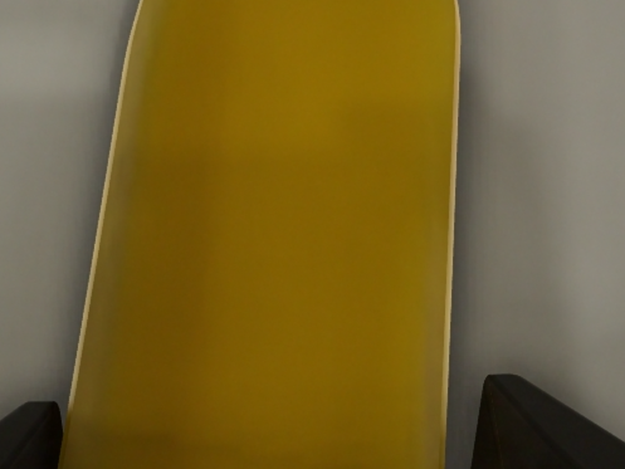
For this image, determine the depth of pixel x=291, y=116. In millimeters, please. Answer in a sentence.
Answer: The picture puts pixel x=291, y=116 at a depth of 82 millimetres.
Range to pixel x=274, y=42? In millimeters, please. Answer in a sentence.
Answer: From the viewpoint of this photo, pixel x=274, y=42 is 85 millimetres away.
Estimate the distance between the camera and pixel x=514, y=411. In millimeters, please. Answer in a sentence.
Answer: Along the camera's viewing axis, pixel x=514, y=411 is 70 millimetres out.
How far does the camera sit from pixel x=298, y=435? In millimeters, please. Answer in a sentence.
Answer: The depth of pixel x=298, y=435 is 74 millimetres.
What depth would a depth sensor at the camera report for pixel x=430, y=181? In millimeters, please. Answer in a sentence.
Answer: The picture puts pixel x=430, y=181 at a depth of 81 millimetres.
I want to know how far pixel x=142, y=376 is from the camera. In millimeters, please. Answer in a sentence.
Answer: In this image, the depth of pixel x=142, y=376 is roughly 75 millimetres.
